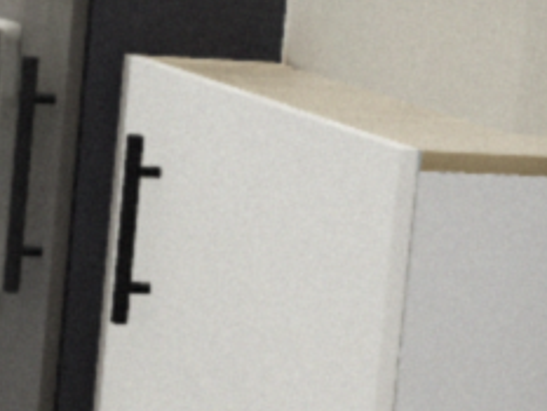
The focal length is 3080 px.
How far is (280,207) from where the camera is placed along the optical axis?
1.894 meters

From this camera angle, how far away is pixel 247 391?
6.339 feet

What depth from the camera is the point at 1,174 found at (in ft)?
7.448

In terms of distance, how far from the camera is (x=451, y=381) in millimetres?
1771

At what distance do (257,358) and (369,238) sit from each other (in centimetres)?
18.0

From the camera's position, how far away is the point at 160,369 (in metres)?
2.076

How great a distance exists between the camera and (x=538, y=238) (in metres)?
1.777

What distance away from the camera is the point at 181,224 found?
204.9cm

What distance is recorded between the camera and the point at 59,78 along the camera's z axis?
7.130 ft

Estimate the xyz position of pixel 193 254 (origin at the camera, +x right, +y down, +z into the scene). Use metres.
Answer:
(-0.052, 0.032, 2.027)

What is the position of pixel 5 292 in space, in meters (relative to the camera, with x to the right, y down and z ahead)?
(-0.198, 0.064, 2.271)
